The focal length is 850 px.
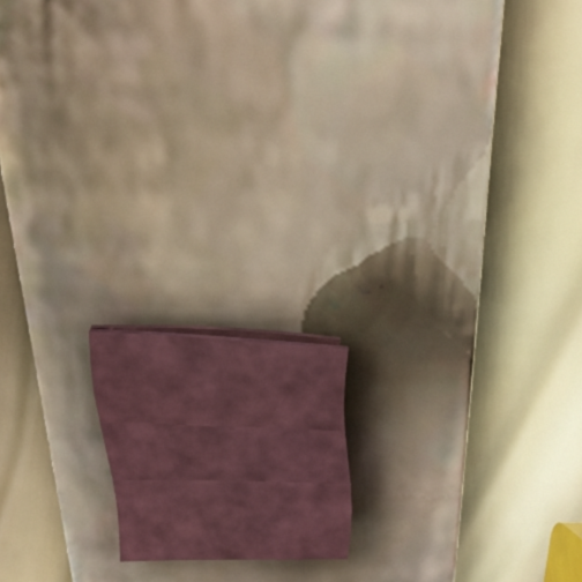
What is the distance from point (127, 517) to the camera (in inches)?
5.47

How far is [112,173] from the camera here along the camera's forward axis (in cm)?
12.2

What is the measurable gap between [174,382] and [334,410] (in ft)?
0.079

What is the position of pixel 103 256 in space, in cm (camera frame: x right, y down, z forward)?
(-2.8, -0.5, 12.7)

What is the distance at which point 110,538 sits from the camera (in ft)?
0.488

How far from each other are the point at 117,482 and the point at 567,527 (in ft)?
0.235

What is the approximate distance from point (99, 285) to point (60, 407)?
0.076 ft

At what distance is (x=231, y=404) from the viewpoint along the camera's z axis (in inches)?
5.05

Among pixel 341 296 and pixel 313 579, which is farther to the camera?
pixel 313 579

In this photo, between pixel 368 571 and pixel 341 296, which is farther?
pixel 368 571

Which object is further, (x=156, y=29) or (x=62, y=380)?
(x=62, y=380)

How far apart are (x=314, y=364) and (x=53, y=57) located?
0.056m

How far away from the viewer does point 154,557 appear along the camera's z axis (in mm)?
141

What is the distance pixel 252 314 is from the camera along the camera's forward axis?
5.12 inches

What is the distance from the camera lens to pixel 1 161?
122 mm

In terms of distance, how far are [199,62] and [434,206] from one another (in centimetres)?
3.8

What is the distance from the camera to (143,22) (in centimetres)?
11.3

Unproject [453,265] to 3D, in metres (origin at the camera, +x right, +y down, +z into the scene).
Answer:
(0.024, -0.004, 0.125)

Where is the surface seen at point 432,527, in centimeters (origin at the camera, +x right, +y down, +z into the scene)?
(2.4, 4.0, 14.5)

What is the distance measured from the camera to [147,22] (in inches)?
4.46

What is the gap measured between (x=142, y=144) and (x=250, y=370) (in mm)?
36
